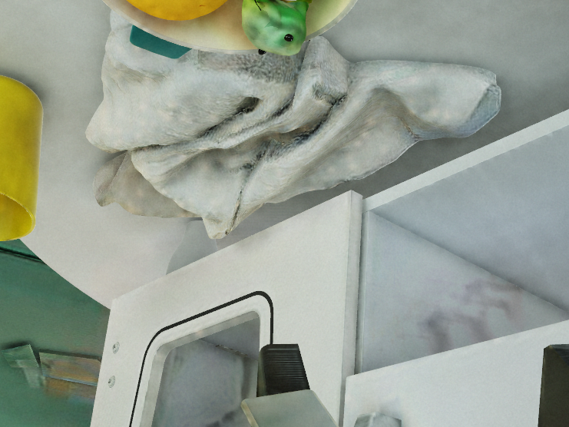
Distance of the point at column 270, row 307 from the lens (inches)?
23.0 in.
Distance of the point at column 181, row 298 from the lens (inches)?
26.2 in.
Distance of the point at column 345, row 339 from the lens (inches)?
20.8 in.
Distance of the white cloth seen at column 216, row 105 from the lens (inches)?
21.1 in.
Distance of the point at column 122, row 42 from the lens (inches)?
20.9 in.
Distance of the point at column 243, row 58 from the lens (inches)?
21.1 in.
